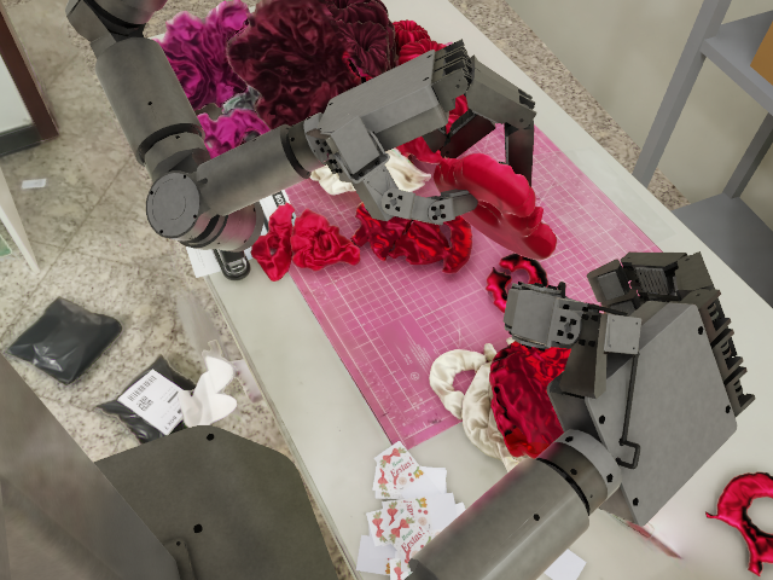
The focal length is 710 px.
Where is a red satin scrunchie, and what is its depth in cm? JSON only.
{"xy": [513, 195], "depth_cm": 52.1}
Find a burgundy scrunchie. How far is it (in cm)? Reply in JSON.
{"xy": [352, 41], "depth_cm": 98.2}
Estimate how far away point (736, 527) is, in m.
0.719
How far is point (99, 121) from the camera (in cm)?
218.9
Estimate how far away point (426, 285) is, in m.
0.909
